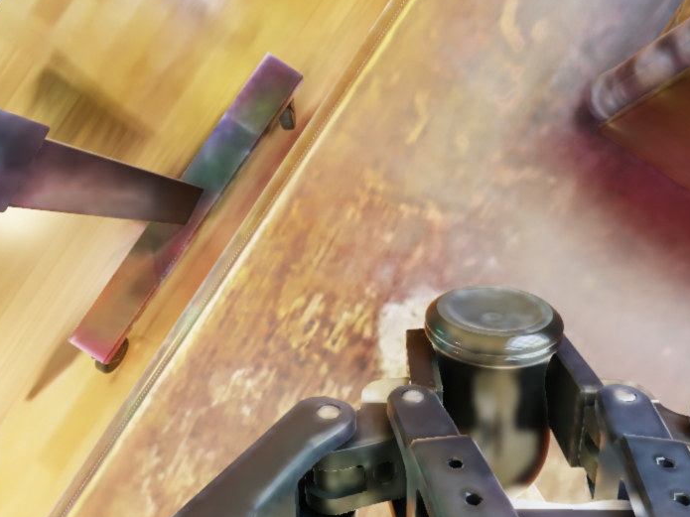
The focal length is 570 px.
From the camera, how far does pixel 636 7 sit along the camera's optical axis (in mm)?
244

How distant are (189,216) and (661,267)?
0.84 metres

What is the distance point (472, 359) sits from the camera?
0.448ft

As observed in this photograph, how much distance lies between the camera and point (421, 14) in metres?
0.25

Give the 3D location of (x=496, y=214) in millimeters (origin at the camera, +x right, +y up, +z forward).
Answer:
(67, 19, 248)

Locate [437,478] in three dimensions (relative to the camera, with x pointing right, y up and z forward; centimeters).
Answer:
(1.5, -3.5, 9.0)

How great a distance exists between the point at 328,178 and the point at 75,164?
0.45 metres

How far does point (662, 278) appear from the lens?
0.794ft

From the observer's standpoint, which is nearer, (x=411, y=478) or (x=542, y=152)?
(x=411, y=478)

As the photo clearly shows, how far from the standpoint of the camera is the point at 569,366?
14.0 centimetres

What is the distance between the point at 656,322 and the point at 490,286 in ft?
0.41

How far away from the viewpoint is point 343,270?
0.831ft

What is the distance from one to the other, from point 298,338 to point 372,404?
127mm

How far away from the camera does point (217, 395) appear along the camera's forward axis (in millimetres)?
257

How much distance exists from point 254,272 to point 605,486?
17.7cm

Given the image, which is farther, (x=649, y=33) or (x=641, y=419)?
(x=649, y=33)

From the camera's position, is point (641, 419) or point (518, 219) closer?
point (641, 419)

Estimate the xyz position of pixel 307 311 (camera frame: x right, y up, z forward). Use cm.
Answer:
(-1.6, -2.3, 25.4)

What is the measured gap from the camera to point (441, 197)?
0.25 meters

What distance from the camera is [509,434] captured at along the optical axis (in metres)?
0.14
